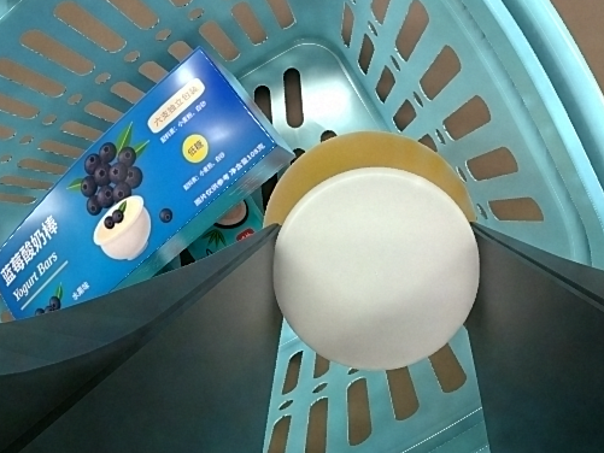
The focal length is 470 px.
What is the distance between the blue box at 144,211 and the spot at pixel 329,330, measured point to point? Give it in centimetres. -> 14.9cm.
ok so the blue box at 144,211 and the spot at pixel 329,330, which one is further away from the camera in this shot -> The blue box at 144,211.
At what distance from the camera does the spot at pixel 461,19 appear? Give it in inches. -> 4.8in.
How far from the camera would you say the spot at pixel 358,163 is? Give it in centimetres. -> 11.4cm.
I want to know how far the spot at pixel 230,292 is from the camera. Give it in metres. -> 0.061m.
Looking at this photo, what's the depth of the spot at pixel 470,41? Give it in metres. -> 0.124m.
